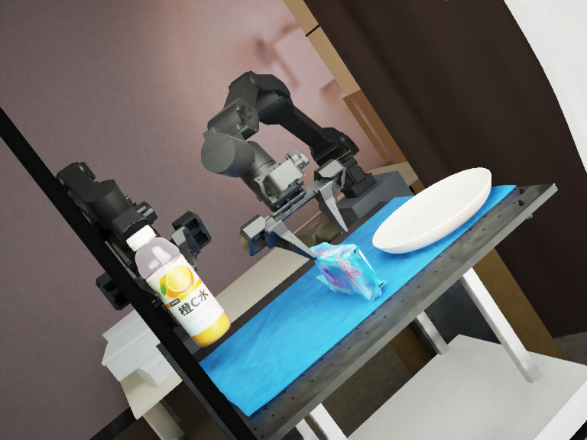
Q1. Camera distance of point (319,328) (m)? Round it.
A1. 0.92

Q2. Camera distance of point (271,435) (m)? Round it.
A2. 0.73

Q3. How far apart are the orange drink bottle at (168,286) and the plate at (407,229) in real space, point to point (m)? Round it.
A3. 0.38

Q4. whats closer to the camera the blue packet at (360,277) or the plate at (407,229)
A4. blue packet

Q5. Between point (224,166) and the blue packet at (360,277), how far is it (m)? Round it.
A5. 0.24

